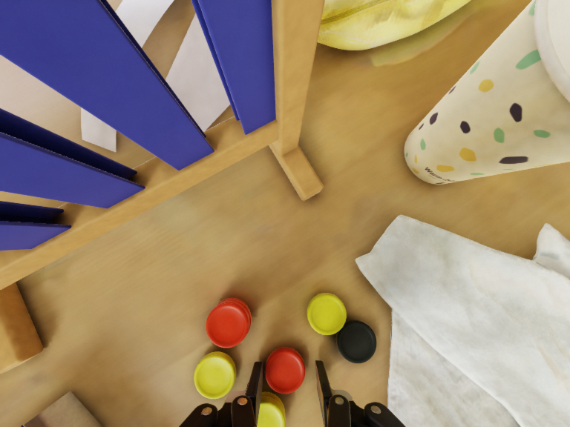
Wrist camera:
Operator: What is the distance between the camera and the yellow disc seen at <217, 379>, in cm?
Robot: ~15.4 cm
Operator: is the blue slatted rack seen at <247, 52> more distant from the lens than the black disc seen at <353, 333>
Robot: No
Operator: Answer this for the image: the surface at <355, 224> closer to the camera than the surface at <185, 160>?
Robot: No
